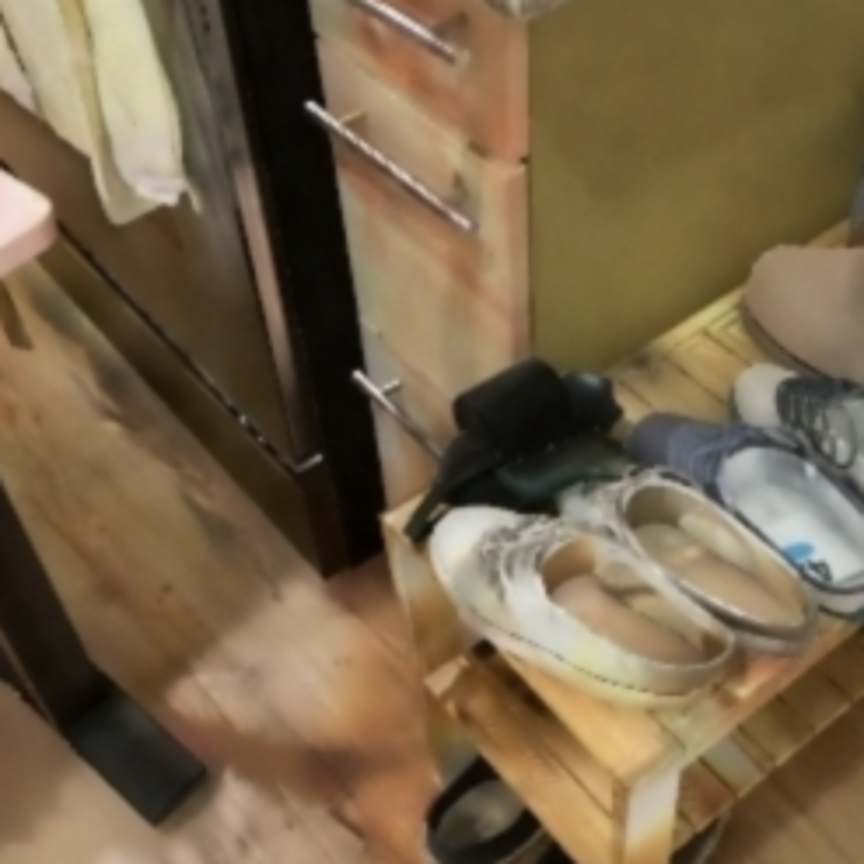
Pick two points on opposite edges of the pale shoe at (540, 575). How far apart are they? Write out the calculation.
Actual size ≈ 22.3 cm
Edge pixels: (441, 521), (721, 675)
Apparent size = √((721 - 441)² + (675 - 521)²) = 320 px
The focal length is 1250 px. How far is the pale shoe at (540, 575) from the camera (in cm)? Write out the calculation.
Distance from the camera = focal length × actual size / apparent size = 1250 × 22.3 / 320 = 87.1 cm
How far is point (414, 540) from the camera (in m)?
0.887
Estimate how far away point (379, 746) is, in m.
1.319
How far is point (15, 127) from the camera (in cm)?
151.3
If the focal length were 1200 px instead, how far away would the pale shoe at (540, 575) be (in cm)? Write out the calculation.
Distance from the camera = focal length × actual size / apparent size = 1200 × 22.3 / 320 = 83.6 cm
